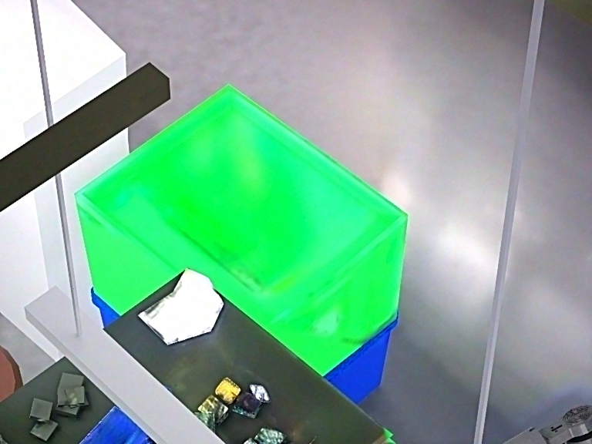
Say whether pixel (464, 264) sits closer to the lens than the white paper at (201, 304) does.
Nope.

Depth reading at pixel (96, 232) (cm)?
Roughly 430 centimeters.

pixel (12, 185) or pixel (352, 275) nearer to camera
Pixel (12, 185).

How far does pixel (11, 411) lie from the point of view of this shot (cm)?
Roughly 383 centimeters.

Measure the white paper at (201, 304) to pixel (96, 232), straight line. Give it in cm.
Roughly 42 centimeters.

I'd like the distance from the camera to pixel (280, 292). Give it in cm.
Roughly 415 centimeters.

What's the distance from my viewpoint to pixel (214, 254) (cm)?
Roughly 421 centimeters.

